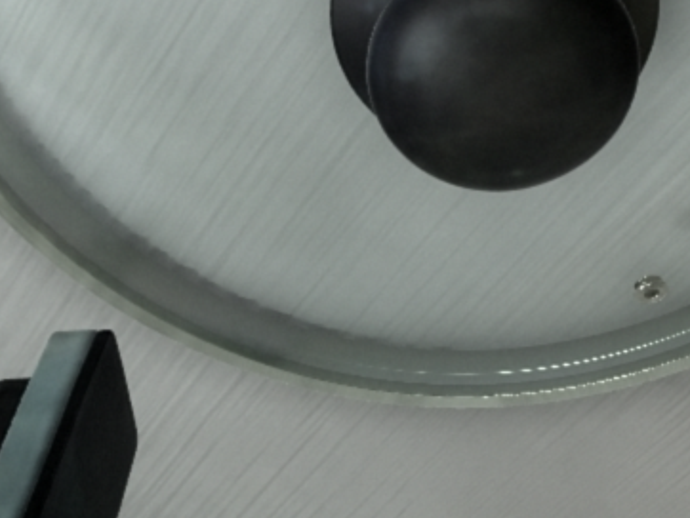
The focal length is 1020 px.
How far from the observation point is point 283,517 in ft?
1.083

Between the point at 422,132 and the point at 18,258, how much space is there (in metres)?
0.138

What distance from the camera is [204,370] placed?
289 millimetres

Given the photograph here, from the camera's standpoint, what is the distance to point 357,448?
0.308m

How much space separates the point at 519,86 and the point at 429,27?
0.67 inches

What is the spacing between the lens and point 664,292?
0.231 m

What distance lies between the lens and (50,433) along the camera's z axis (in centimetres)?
11.0

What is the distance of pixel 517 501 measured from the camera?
0.322m

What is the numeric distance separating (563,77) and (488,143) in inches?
0.66

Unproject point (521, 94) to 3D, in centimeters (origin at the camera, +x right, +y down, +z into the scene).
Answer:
(2.8, -2.6, 15.8)

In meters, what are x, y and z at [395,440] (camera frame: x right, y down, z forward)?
(0.015, 0.052, 0.305)

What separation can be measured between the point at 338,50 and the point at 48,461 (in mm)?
102

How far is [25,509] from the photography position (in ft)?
0.340

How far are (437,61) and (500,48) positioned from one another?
0.033ft

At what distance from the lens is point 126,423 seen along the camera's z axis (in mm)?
130

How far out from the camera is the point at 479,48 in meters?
0.155

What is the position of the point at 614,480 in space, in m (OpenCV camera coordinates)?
(0.082, 0.067, 0.314)
